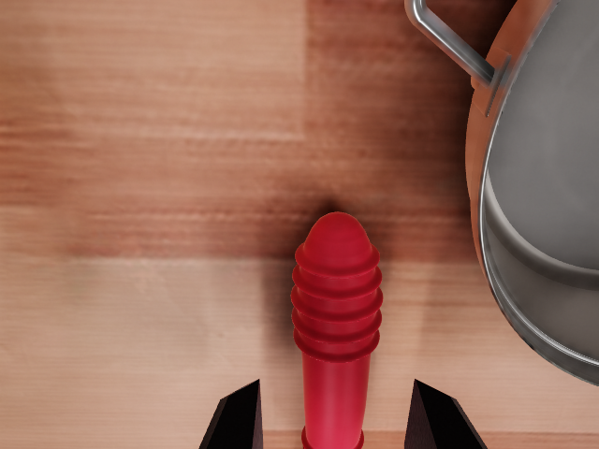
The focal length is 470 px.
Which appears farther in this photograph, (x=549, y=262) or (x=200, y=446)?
(x=549, y=262)

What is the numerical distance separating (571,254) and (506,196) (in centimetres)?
2.5

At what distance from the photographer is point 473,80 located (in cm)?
8.5

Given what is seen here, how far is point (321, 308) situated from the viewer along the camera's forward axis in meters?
0.107

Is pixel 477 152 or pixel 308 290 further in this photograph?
pixel 308 290

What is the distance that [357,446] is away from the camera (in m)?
0.132

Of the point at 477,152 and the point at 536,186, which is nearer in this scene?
the point at 477,152

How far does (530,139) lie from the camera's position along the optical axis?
10.7cm

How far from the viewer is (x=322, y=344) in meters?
0.110

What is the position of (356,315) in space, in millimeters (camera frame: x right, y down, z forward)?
(13, 20, 106)

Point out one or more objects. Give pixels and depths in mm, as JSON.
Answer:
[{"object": "spoon", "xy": [349, 296], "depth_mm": 104}]

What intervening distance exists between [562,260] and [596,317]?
0.015m

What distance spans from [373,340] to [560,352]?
4.0 centimetres

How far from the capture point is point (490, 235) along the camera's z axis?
11.1 centimetres

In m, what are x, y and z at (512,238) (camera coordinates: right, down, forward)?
(0.053, 0.003, 0.118)

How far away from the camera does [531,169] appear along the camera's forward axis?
0.110m

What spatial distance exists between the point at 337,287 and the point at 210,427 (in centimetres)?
4.1

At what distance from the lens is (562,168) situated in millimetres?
110
